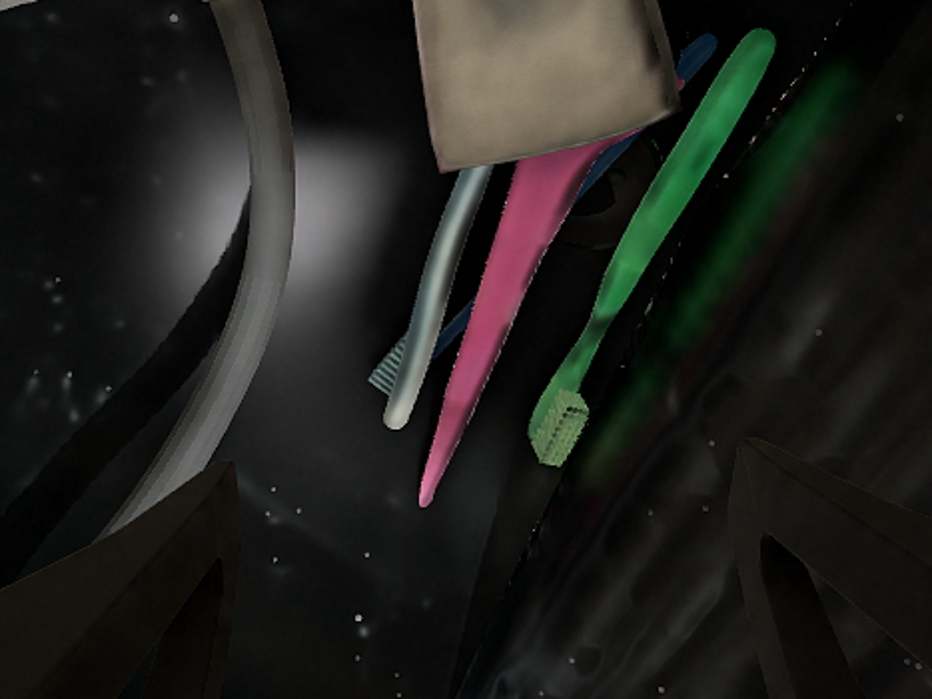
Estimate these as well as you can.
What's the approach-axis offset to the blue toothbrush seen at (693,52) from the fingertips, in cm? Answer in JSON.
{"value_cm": 23.3}
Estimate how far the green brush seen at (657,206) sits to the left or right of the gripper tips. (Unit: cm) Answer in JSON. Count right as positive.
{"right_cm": 7.4}
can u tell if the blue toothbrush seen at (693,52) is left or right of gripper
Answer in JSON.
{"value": "right"}
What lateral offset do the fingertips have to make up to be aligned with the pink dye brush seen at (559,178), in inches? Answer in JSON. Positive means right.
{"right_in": 1.6}
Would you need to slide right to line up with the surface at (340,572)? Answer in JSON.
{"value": false}
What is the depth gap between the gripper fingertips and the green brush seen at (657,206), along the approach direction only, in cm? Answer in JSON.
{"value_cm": 22.6}
